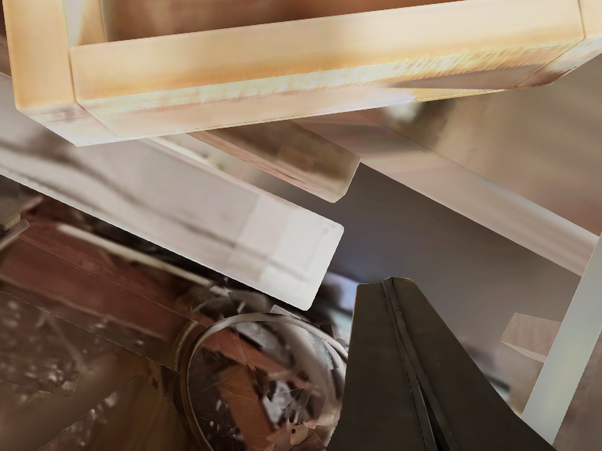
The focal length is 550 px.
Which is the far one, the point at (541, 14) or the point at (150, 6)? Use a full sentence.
Of the point at (541, 14) and the point at (150, 6), the one farther from the camera is the point at (150, 6).
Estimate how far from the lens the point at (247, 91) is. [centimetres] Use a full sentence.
The picture puts the point at (247, 91) at a depth of 13.6 cm.
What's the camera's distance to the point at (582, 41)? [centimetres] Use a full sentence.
The point at (582, 41) lies at roughly 13.7 cm from the camera.
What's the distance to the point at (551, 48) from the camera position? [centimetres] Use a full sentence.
The point at (551, 48) lies at roughly 13.8 cm from the camera.
